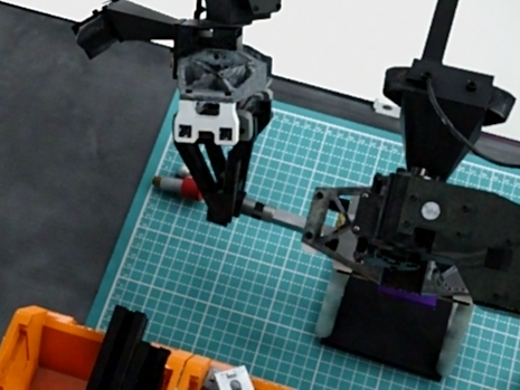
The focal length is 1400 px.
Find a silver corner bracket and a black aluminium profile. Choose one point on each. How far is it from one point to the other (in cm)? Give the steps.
Silver corner bracket: at (244, 381), depth ≈ 82.8 cm
Black aluminium profile: at (128, 335), depth ≈ 84.4 cm
Offset across the image ≈ 7.4 cm
Depth offset = 84.4 − 82.8 = 1.6 cm
Total distance = √(offset across the image² + depth offset²) = √(7.4² + 1.6²) = 7.6 cm
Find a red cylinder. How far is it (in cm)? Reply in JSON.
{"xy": [189, 189], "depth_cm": 119.4}
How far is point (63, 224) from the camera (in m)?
1.20
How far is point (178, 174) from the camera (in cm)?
120.5
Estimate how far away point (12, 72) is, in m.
1.28
